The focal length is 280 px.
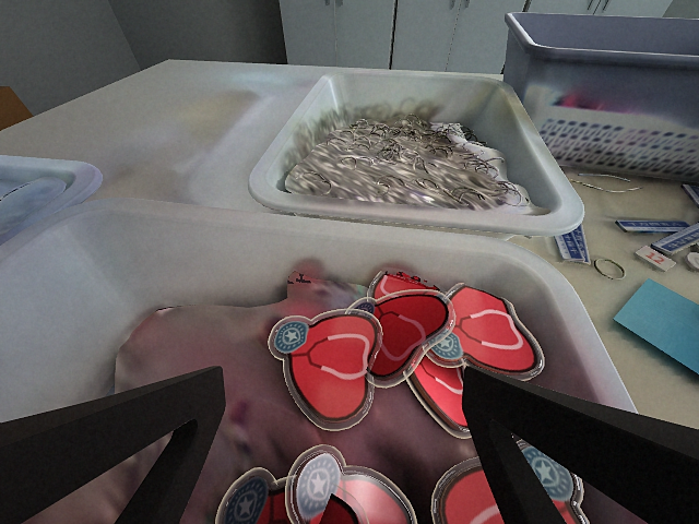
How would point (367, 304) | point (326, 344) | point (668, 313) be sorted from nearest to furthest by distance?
point (326, 344)
point (367, 304)
point (668, 313)

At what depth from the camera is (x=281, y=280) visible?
0.190 metres

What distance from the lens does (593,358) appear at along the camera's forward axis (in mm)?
120

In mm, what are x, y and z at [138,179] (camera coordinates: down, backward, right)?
(-111, -370, -284)

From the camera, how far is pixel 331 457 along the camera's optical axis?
101mm

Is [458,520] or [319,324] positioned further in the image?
[319,324]

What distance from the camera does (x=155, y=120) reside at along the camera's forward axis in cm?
50.2

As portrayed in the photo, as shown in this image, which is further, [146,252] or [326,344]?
[146,252]

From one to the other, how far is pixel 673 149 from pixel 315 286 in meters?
0.472

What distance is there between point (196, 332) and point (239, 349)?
0.048 metres

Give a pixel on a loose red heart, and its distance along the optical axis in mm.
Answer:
[332,359], 129 mm

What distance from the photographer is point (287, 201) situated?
0.196m

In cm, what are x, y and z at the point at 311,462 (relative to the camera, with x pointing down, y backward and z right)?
(7.0, -9.7, -1.3)

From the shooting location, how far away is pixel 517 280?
6.30 inches

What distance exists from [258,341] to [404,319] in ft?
0.284

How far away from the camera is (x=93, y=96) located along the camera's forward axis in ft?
1.922

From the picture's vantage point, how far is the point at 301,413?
4.79 inches

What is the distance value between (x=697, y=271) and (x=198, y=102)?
0.786 m
